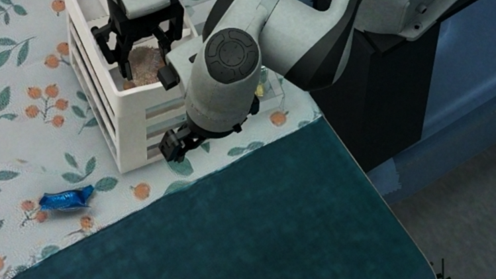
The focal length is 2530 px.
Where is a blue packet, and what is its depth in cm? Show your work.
Pixel: (49, 199)
Edge pixels: (40, 205), (88, 196)
Size in pixels = √((88 - 40)² + (205 - 196)²) = 49 px
Physical size ≈ 7.3 cm
Depth = focal length · physical size / size in pixels = 2530 · 7.3 / 49 = 376.9 cm
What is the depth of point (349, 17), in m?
3.25
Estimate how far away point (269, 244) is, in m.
3.79
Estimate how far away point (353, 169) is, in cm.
384.5
